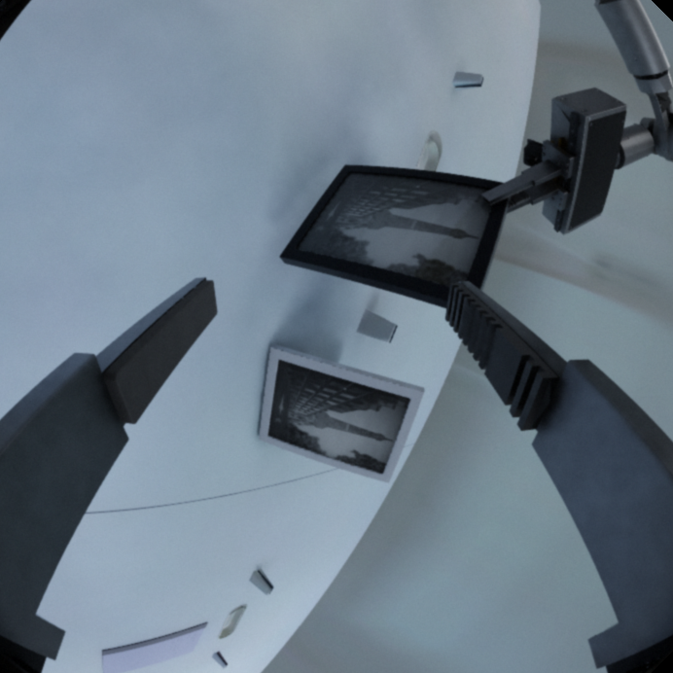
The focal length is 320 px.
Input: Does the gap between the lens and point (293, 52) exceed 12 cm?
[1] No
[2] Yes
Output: [2]
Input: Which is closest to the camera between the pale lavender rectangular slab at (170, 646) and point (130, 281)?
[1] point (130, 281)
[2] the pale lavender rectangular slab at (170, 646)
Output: [1]
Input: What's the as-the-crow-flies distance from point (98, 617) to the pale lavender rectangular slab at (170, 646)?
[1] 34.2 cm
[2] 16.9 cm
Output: [1]
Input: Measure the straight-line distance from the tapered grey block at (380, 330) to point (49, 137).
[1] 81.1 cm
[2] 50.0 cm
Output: [2]
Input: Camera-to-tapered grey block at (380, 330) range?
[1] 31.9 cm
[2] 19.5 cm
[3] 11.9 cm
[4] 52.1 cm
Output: [4]
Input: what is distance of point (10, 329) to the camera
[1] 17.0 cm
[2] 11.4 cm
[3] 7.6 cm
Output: [1]
